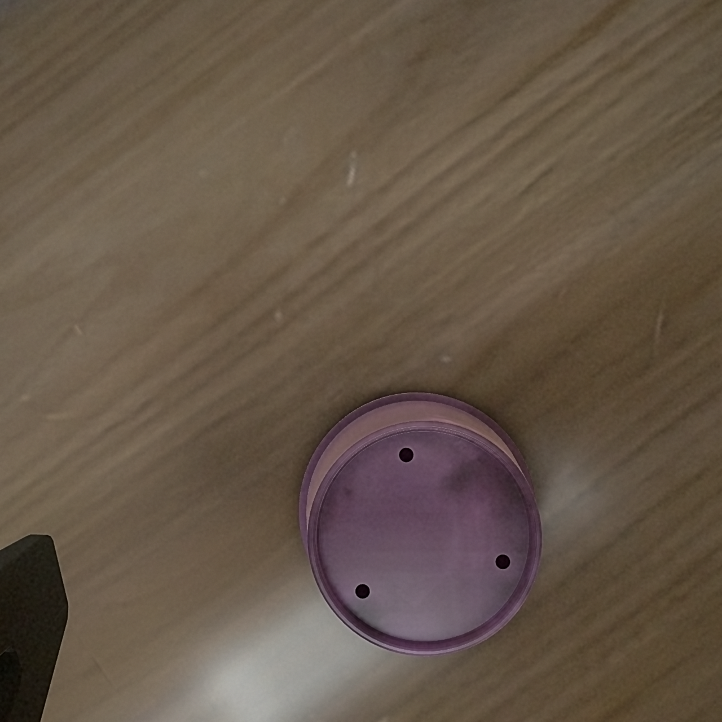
Operator: What's the depth of the purple round container located at (453, 519) in this frame? (in metres) Leave out the unit.
Robot: 0.182
Operator: Which of pixel (427, 481) or pixel (572, 695) is the shorter distance from the camera?
Robot: pixel (427, 481)
Operator: Say the depth of pixel (396, 313). (in metres) Leave out the unit.
Robot: 0.222
Operator: Depth reading at pixel (492, 52)? (in metres) Leave out the unit.
Robot: 0.223
Operator: Is pixel (613, 98) less than 0.095 metres from the camera? (Y/N)
Robot: N
Operator: Pixel (650, 576) — depth? (in metres) Leave out the unit.
Robot: 0.219
Operator: camera to pixel (570, 654) distance pls
(in metres) Leave out the unit.
Robot: 0.219
